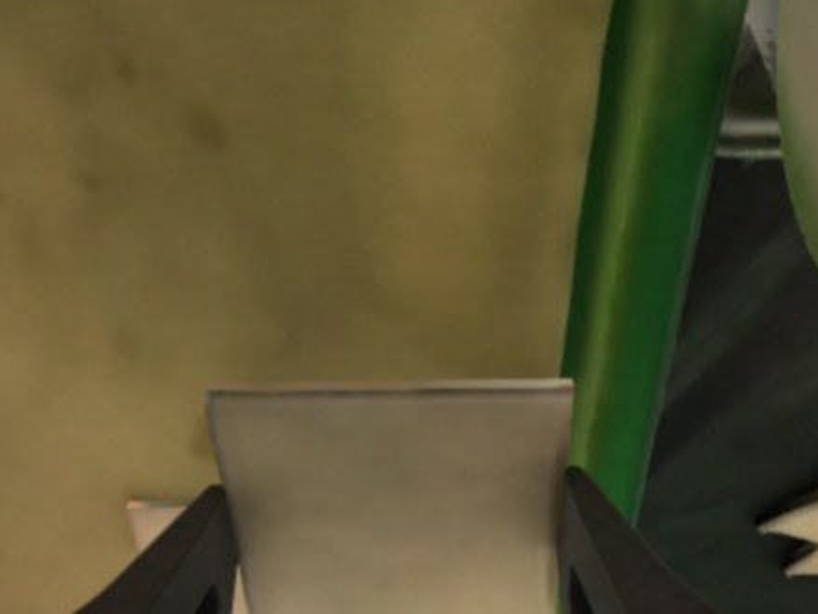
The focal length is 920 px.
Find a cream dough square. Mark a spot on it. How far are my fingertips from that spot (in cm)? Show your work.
Where the fingertips would meet: at (395, 504), depth ≈ 14.3 cm
Cream dough square: at (464, 500), depth ≈ 13.9 cm
Ahead = object depth - fingertip depth = 13.9 - 14.3 = -0.4 cm
Right of the fingertips ≈ 1.1 cm
Down from the fingertips ≈ -0.1 cm
Straight-line distance = sqrt(ahead^2 + right^2 + down^2) = sqrt((-0.4)^2 + 1.1^2 + (-0.1)^2) = 1.2 cm
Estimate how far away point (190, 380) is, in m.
0.19
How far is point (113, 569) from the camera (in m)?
0.22
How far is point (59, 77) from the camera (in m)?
0.15
